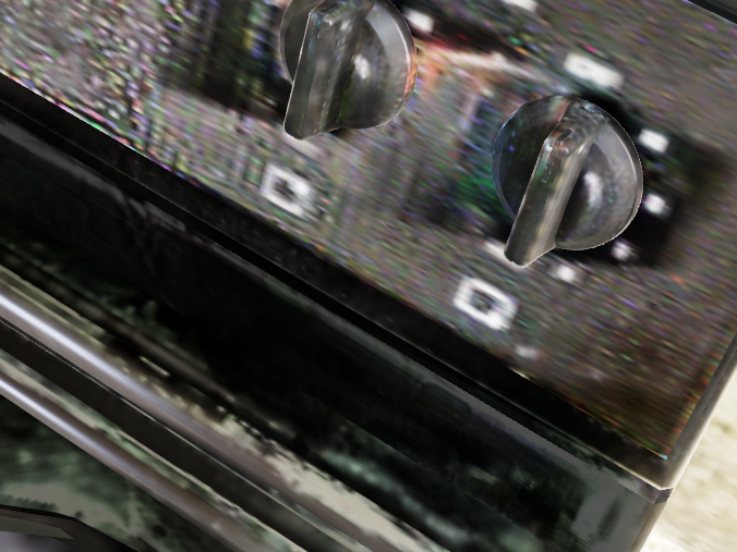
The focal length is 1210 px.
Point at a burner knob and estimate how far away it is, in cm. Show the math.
Position in the image: (592, 194)
Endpoints: (555, 94), (578, 250)
Size in the image = sqrt((578 - 555)**2 + (250 - 94)**2) = 158 px
Real size ~ 4.4 cm
Depth = focal length * real size / size in the image = 1210 * 4.4 / 158 = 33.7 cm
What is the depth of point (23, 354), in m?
0.51
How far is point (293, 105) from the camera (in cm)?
33.3
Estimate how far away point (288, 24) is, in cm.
34.3
